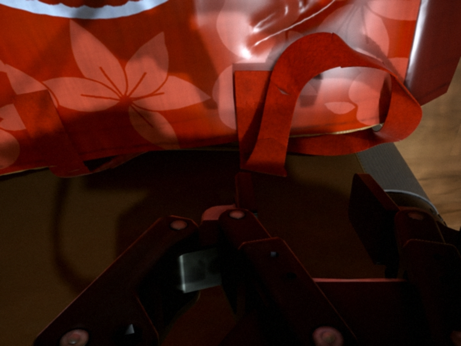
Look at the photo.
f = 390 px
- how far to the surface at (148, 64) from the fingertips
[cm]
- 9.3 cm
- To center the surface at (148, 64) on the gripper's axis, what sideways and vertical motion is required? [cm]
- 7.0 cm left, then 5.0 cm up
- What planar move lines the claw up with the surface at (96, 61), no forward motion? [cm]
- 9.4 cm left, then 5.2 cm up
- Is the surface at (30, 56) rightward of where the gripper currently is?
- No
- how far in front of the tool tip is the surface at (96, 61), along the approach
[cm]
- 3.5 cm
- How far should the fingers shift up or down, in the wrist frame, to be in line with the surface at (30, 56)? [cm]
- 5.4 cm up
